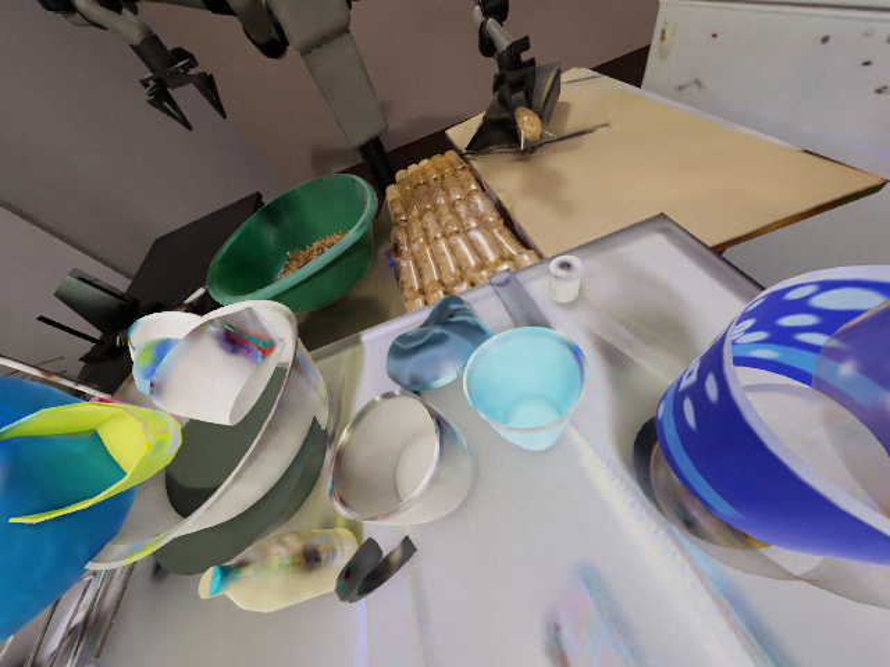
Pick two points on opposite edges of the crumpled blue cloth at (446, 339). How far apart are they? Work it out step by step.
True span ≈ 12.6 cm
Edge pixels: (396, 384), (475, 315)
Span in pixels = √((475 − 396)² + (384 − 315)²) = 105 px
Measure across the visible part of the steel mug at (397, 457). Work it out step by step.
True span ≈ 11.5 cm
Edge pixels: (332, 457), (472, 457)
Span in pixels = 472 − 332 = 140 px
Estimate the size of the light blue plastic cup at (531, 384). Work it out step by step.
True span ≈ 7.8 cm
Edge pixels: (475, 350), (574, 411)
Span in pixels = √((574 − 475)² + (411 − 350)²) = 116 px
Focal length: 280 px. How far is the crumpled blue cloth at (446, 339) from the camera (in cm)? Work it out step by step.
Distance = focal length × true span / span in pixels = 280 × 12.6 / 105 = 33.6 cm
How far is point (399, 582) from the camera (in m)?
0.249
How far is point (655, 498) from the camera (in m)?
0.204
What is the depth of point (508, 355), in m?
0.234
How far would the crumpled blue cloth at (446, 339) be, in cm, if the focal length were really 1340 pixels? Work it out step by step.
Distance = focal length × true span / span in pixels = 1340 × 12.6 / 105 = 160.8 cm
